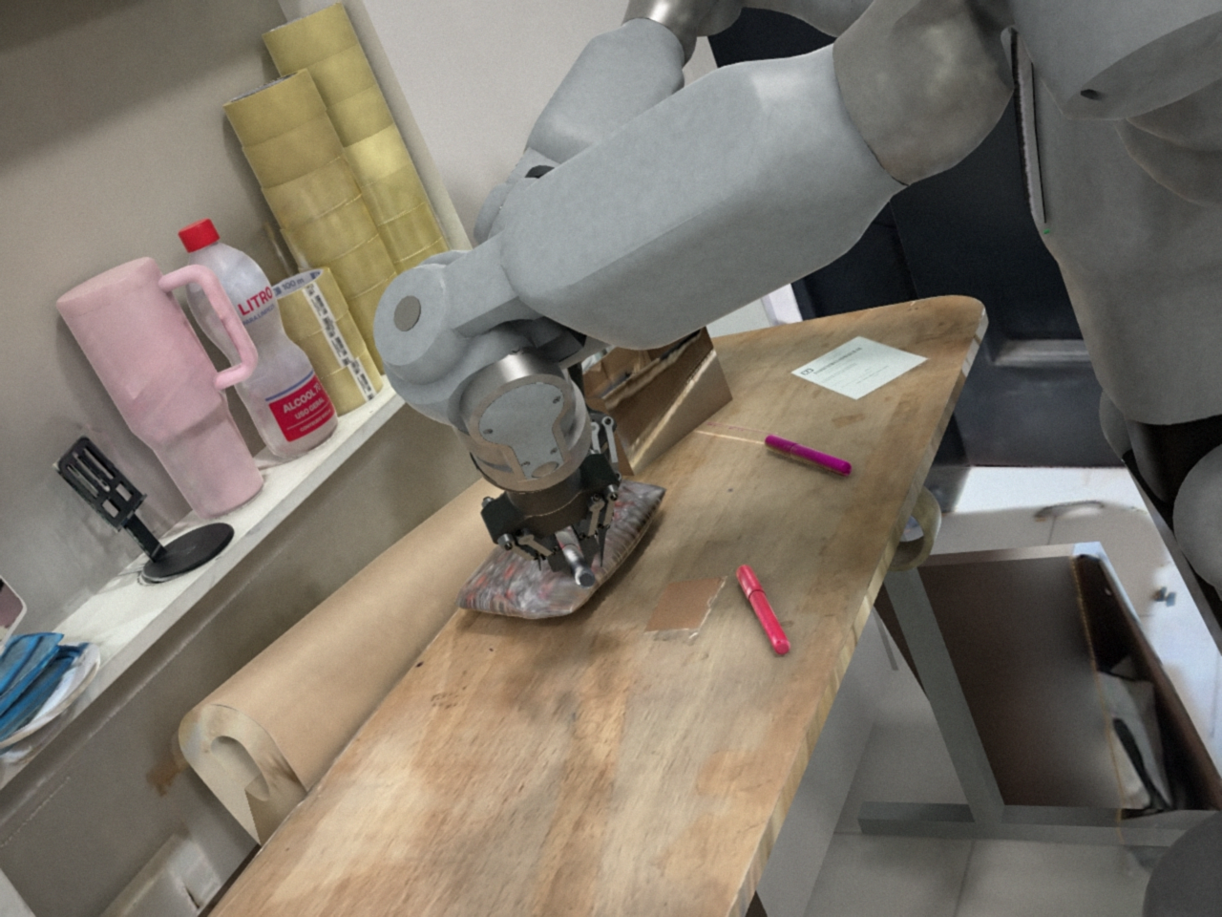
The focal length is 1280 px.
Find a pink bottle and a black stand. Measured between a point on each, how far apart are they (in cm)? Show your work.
Pink bottle: at (195, 426), depth ≈ 117.2 cm
Black stand: at (207, 543), depth ≈ 115.3 cm
Difference across the image ≈ 10.7 cm
Depth difference = 117.2 − 115.3 = 1.9 cm
Total distance = √(difference across the image² + depth difference²) = √(10.7² + 1.9²) = 10.9 cm
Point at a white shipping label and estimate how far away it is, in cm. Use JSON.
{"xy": [841, 372], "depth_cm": 149.4}
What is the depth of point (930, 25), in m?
0.511
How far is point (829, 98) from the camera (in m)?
0.535
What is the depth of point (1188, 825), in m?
1.879
